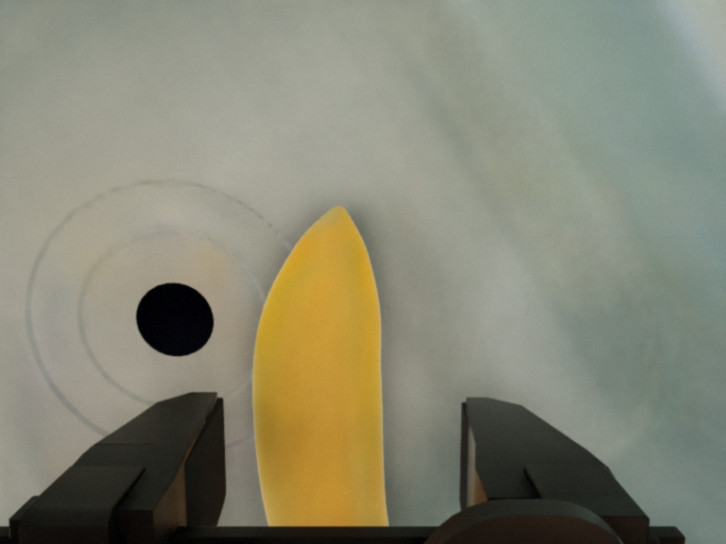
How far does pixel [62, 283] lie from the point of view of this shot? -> 0.151 m
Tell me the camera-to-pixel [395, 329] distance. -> 0.154 m
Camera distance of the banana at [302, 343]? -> 0.126 m
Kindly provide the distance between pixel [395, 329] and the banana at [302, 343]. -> 0.034 m
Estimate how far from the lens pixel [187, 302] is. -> 0.174 m
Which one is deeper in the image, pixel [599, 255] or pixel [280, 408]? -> pixel [599, 255]
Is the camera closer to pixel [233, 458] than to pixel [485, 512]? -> no
